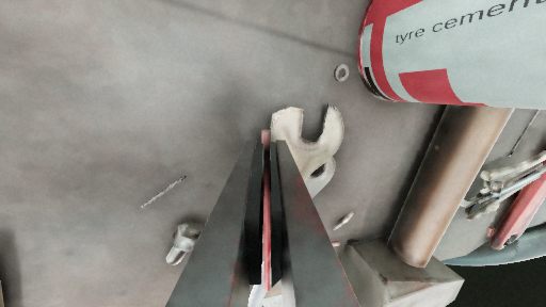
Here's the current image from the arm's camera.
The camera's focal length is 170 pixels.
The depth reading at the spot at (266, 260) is 9.1 centimetres.
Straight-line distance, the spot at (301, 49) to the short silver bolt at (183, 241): 12.5 centimetres.
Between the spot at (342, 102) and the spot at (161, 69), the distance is 10.1 centimetres.
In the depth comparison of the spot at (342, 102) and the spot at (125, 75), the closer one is the spot at (125, 75).
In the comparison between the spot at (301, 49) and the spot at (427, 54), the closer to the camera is the spot at (427, 54).
